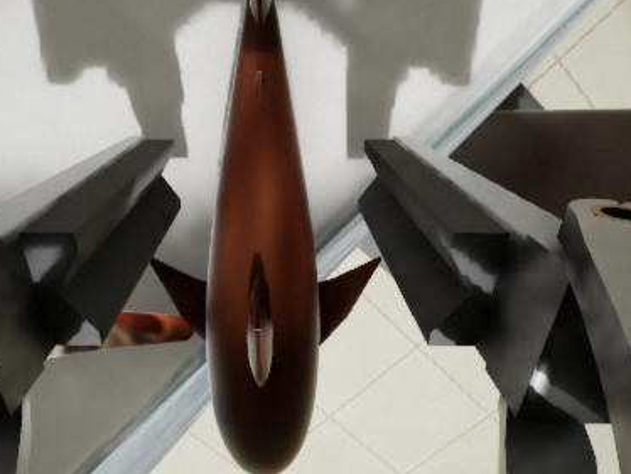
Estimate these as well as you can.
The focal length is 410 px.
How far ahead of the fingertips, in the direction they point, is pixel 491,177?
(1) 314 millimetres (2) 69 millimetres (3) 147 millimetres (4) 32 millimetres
1

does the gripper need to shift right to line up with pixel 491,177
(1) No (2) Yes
2

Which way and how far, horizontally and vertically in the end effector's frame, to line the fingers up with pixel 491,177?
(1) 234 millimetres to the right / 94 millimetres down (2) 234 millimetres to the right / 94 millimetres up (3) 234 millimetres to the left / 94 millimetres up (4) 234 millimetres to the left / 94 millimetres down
1

